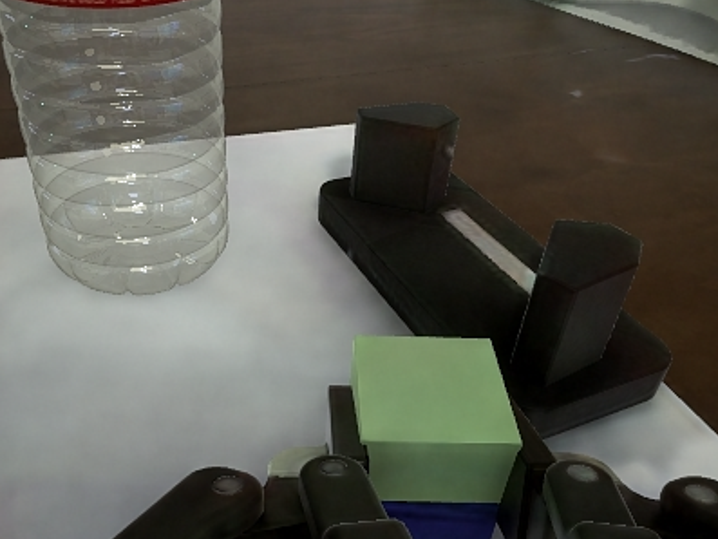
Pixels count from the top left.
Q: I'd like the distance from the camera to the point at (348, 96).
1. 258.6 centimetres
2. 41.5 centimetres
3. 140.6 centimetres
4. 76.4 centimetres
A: 2
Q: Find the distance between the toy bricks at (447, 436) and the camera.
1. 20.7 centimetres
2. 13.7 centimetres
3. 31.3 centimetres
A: 2
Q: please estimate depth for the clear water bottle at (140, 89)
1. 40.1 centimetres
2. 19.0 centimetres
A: 2
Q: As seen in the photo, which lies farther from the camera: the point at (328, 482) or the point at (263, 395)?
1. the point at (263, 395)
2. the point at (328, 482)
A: 1
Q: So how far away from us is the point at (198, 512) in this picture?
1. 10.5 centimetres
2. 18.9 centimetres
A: 1
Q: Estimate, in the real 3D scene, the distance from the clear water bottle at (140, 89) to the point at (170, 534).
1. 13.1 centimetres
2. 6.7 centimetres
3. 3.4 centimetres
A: 1
